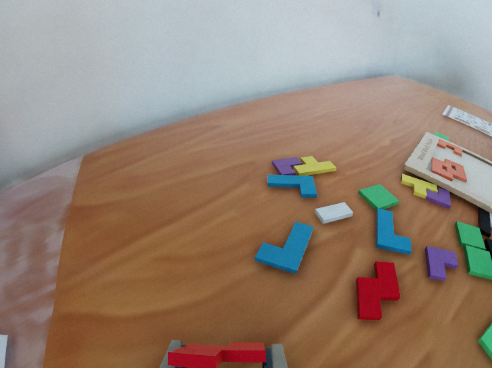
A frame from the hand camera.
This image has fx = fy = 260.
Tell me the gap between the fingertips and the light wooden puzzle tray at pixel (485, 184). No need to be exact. 0.36 m.
